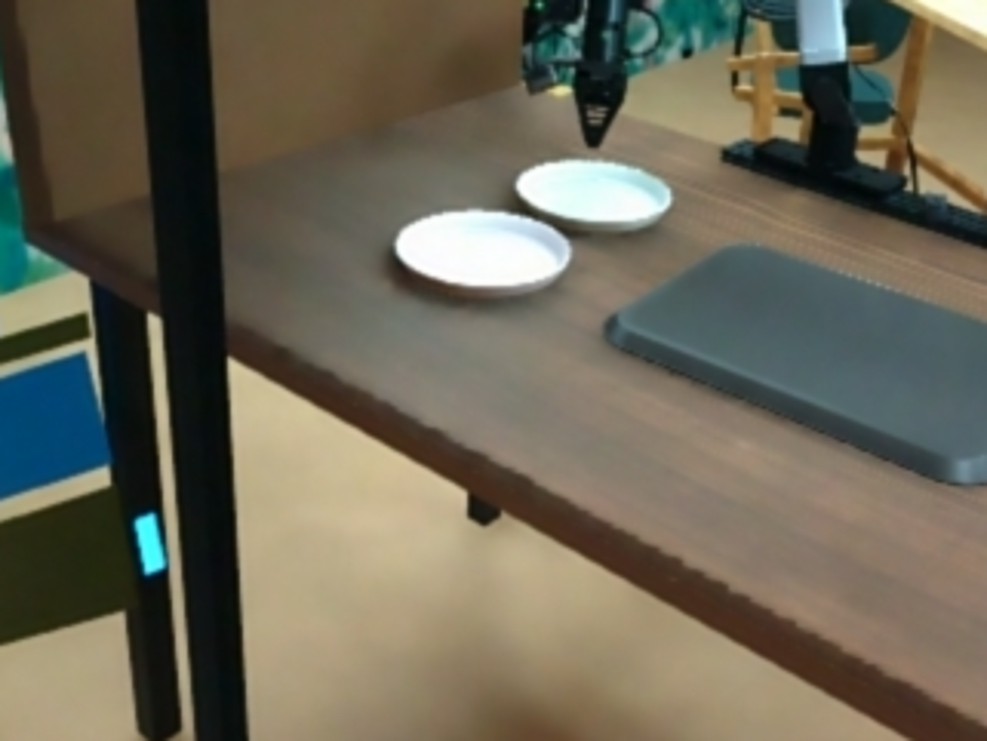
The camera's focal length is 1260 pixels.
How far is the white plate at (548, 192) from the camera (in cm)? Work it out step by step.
True size ≈ 18.3 cm
Opposite edges: (516, 189), (666, 204)
Size in pixels = sqrt((666 - 516)^2 + (204 - 189)^2) = 151 px
Distance = focal length * true size / size in pixels = 1260 * 18.3 / 151 = 152.7 cm
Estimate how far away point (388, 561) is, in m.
2.089
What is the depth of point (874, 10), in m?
2.782
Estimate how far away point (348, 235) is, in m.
1.414
